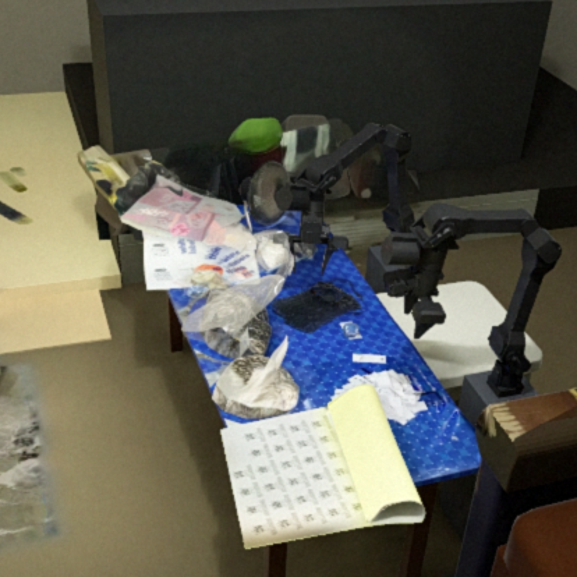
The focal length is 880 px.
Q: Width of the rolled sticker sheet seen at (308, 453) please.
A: 1.1 feet.
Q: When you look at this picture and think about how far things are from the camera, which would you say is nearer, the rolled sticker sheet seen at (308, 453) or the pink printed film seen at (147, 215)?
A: The rolled sticker sheet.
